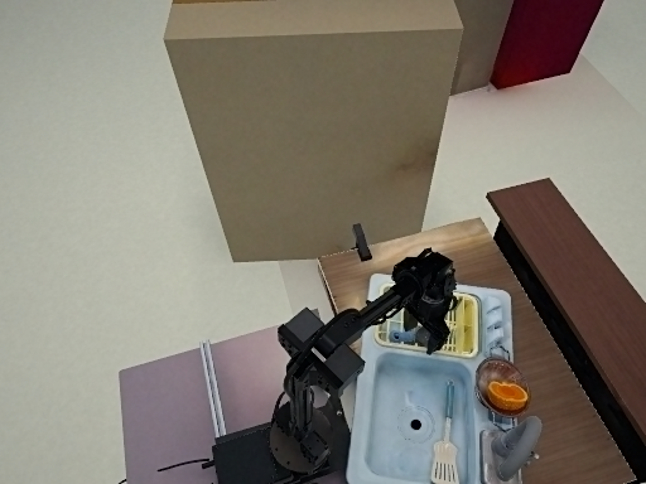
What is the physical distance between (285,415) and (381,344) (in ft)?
0.699

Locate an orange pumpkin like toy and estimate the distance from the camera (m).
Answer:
(505, 401), 0.777 m

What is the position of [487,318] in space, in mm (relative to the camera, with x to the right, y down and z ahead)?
(305, 141, 900)

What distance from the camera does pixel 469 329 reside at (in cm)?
89.4

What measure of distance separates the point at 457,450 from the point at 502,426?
0.297 ft

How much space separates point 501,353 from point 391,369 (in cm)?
19.8

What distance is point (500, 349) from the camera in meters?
0.853

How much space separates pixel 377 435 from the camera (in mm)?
849

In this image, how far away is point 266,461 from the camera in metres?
0.811

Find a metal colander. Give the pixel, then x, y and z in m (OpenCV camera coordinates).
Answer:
[504, 372], at (0.312, 0.225, 0.837)

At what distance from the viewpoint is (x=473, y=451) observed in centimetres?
79.4

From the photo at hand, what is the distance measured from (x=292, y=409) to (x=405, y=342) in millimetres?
334

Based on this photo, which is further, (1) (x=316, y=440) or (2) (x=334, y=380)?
(1) (x=316, y=440)

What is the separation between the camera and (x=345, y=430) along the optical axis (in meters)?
0.899

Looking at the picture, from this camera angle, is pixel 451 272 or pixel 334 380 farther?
pixel 451 272

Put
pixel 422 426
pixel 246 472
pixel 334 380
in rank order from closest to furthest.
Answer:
pixel 334 380, pixel 246 472, pixel 422 426

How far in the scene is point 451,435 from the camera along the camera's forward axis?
0.848 meters

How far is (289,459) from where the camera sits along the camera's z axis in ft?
2.563

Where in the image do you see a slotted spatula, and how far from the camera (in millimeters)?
(443, 454), 828 millimeters

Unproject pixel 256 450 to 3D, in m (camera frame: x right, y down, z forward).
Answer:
(-0.112, 0.353, 0.821)
